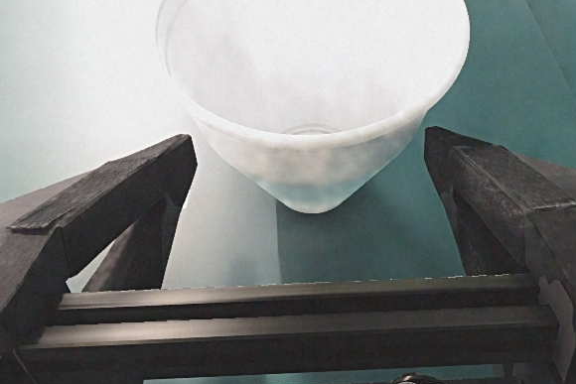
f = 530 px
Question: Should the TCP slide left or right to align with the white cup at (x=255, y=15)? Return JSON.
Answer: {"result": "left"}

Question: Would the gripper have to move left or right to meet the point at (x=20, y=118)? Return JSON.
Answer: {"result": "left"}

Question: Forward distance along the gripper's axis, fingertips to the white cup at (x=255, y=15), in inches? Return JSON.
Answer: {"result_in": 1.3}

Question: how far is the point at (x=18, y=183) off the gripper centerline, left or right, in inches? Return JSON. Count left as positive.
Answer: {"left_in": 4.3}

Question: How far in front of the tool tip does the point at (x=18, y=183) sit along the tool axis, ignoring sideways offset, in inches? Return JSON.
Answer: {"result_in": 1.0}

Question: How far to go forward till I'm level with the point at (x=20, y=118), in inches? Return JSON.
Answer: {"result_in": 2.2}

